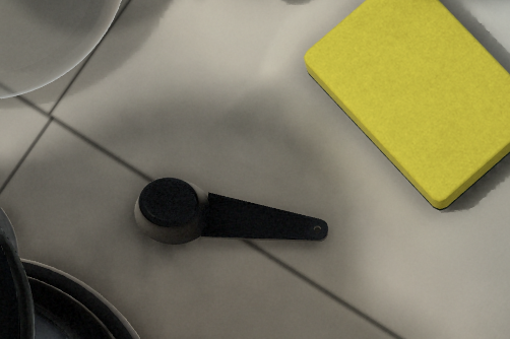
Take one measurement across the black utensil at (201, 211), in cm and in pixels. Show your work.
Actual size ≈ 8.0 cm
Edges: (134, 211), (289, 211)
Size in pixels = 289 − 134 = 155 px
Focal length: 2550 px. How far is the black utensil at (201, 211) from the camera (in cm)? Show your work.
Depth = focal length × actual size ÷ size in pixels = 2550 × 8.0 ÷ 155 = 131.6 cm
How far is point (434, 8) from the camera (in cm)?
132.0
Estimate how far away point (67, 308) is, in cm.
128.2
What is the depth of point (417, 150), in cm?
130.0
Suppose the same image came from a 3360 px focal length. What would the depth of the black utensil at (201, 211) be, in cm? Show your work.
Depth = focal length × actual size ÷ size in pixels = 3360 × 8.0 ÷ 155 = 173.4 cm
